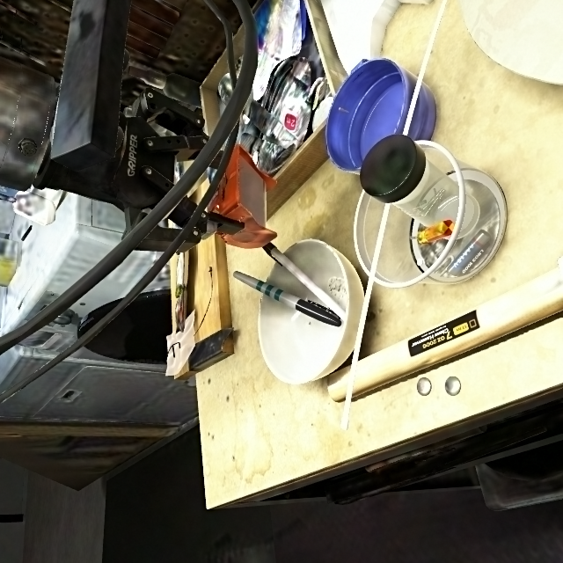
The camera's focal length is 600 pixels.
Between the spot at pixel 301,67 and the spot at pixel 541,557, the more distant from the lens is the spot at pixel 541,557.
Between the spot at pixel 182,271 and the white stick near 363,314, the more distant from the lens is the spot at pixel 182,271.
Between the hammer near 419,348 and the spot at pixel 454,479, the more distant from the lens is the spot at pixel 454,479.
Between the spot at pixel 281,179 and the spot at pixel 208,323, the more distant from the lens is the spot at pixel 208,323.
